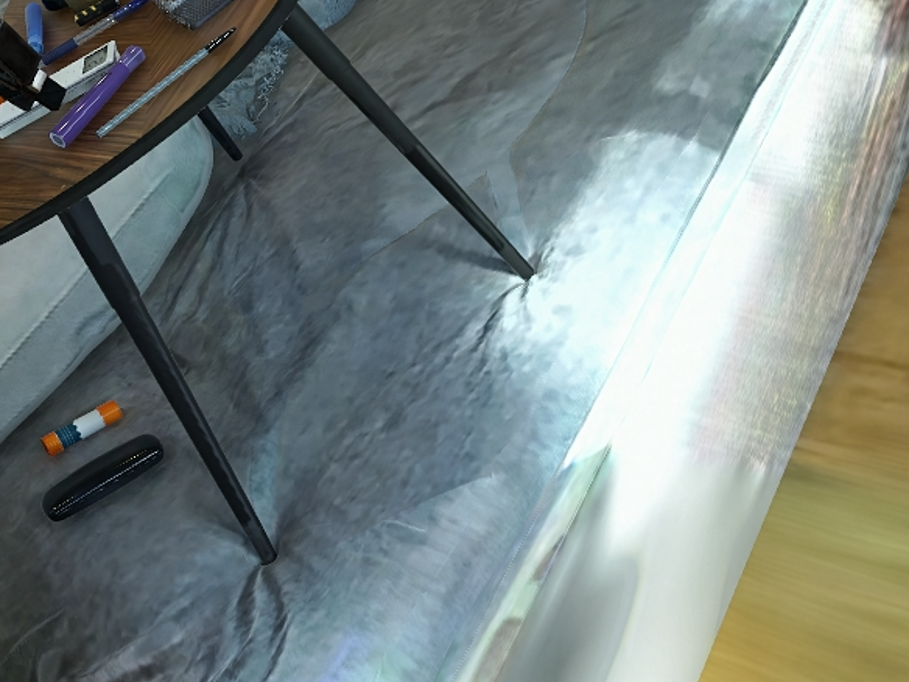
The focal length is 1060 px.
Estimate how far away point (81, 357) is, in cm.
152.7
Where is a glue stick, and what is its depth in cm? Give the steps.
Pixel: (84, 430)
Endpoints: (45, 448), (102, 417)
Size in the image = √((102 − 45)² + (448 − 417)²) = 65 px
Real size ≈ 8.1 cm
Distance from the camera = focal length × real size / size in the image = 1060 × 8.1 / 65 = 132.1 cm
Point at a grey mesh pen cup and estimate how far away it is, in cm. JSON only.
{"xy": [203, 10], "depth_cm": 97.7}
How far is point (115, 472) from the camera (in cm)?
128.1
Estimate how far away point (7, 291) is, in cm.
144.6
